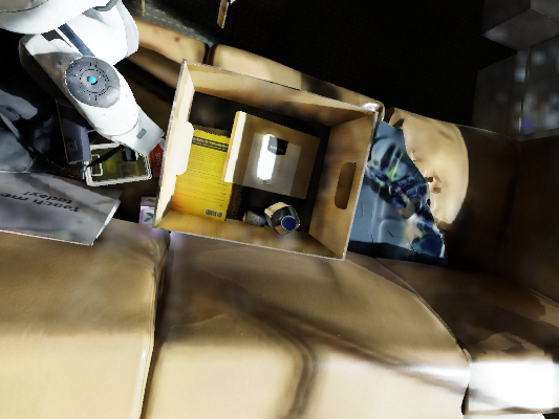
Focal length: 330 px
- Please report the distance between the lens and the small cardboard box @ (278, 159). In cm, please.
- 79.3 cm
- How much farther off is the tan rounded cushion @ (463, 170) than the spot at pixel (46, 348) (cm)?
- 67.1 cm
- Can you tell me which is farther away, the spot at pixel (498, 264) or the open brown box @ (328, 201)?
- the spot at pixel (498, 264)
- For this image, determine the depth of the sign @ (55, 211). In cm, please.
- 59.2 cm
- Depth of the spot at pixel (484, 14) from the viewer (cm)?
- 178.6 cm
